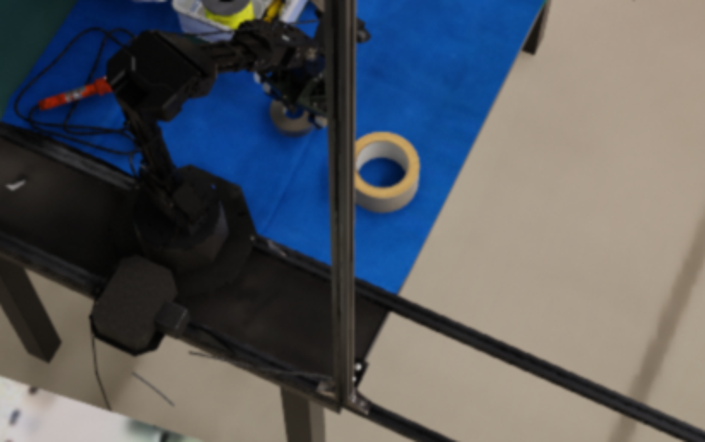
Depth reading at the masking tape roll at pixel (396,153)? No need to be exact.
~2.1 m
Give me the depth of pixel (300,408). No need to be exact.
~2.3 m
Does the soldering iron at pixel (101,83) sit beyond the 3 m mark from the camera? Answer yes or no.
no
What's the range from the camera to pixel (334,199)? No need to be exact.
~1.4 m
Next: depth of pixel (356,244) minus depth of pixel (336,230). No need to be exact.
~0.6 m
